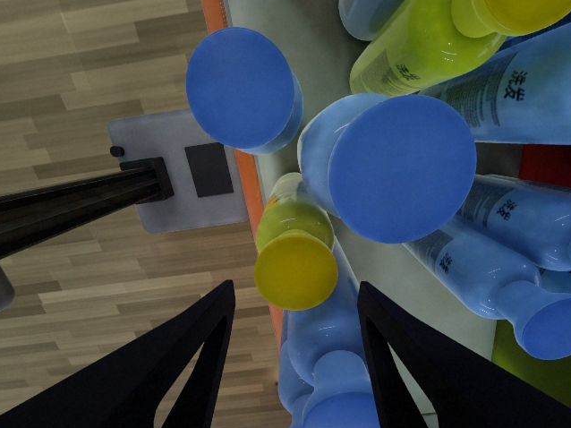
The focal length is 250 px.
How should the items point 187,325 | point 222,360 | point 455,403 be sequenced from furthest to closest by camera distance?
1. point 222,360
2. point 187,325
3. point 455,403

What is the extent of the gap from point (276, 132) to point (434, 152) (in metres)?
0.06

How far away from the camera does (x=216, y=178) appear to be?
103.6 centimetres

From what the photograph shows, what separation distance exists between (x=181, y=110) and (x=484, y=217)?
103.9 cm

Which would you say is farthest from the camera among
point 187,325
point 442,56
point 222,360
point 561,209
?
point 561,209

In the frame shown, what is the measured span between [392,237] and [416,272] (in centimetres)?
28.8

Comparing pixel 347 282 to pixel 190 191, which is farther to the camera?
pixel 190 191

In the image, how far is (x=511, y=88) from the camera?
0.459ft

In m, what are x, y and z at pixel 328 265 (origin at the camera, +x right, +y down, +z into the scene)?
(0.021, 0.024, 0.116)

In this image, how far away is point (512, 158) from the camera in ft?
0.92

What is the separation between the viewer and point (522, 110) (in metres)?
0.14

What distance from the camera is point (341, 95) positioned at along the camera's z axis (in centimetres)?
27.0

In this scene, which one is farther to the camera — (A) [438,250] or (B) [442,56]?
(A) [438,250]

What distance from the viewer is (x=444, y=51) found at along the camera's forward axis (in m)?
0.12

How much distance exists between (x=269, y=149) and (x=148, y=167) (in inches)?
37.06

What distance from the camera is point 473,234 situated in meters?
0.19

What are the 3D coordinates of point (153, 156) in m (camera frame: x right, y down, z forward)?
(-0.509, -0.219, 1.029)

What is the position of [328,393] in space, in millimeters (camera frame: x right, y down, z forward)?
(19, 79, 106)

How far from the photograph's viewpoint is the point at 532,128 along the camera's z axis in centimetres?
13.6

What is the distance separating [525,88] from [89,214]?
0.79 m

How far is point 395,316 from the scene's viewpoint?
7.4 cm

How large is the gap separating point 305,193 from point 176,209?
40.04 inches

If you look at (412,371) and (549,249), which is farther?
(549,249)
